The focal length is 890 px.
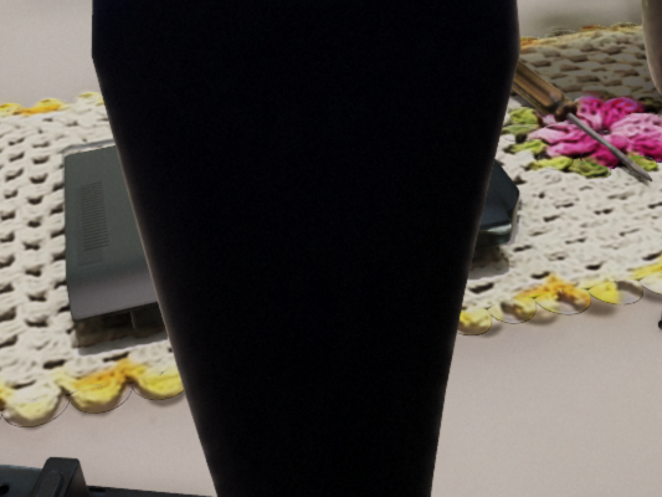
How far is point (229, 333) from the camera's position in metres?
0.063

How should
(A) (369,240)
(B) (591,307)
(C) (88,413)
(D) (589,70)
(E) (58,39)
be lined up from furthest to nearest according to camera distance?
(E) (58,39), (D) (589,70), (B) (591,307), (C) (88,413), (A) (369,240)

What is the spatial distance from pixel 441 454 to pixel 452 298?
0.994ft

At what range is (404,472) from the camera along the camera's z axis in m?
0.073

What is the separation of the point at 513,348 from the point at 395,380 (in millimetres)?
346

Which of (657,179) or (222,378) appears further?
(657,179)

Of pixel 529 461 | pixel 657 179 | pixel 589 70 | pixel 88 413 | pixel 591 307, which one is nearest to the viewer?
pixel 529 461

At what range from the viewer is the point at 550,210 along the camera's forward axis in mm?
481

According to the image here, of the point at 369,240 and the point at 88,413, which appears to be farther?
the point at 88,413

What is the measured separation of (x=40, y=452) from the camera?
14.03 inches

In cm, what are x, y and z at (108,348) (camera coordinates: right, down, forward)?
(-10.1, 4.5, 40.0)

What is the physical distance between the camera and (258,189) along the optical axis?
0.055 metres

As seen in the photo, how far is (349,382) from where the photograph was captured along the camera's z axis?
0.214 feet

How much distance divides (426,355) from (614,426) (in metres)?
0.324

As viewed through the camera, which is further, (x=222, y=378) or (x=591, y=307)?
(x=591, y=307)

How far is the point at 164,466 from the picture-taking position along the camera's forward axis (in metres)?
0.350

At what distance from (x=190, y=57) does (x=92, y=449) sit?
333mm

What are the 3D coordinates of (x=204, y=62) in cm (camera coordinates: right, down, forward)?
(-0.7, -1.0, 5.0)

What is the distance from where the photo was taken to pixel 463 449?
1.165 feet

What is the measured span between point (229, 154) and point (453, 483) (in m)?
0.308

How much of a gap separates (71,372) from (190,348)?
0.343m

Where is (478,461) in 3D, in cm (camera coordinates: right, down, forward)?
(5.8, 8.3, 35.0)

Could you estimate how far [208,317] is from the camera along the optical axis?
62 millimetres
